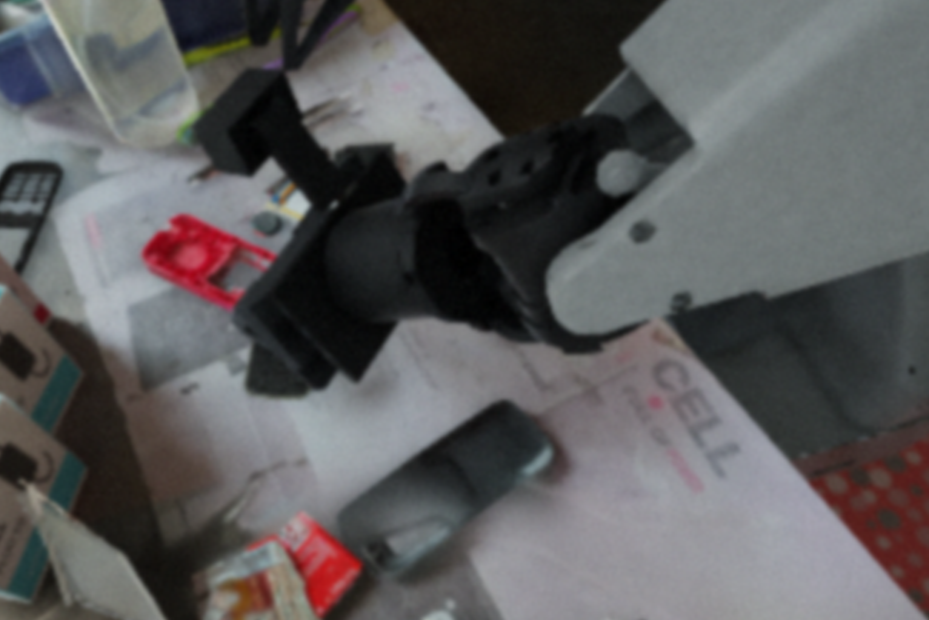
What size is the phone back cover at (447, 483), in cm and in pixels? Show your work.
Physical size ≈ 12.1 cm
Opposite edges: (354, 551), (534, 421)
Size in pixels = sqrt((534 - 354)^2 + (551 - 421)^2) = 222 px
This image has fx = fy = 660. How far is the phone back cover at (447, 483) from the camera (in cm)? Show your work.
Distance = focal length * physical size / size in pixels = 660 * 12.1 / 222 = 36.0 cm
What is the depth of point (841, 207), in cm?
18.4
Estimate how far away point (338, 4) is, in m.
0.48
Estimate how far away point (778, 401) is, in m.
0.96
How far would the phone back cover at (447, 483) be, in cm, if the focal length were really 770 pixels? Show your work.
Distance = focal length * physical size / size in pixels = 770 * 12.1 / 222 = 42.0 cm
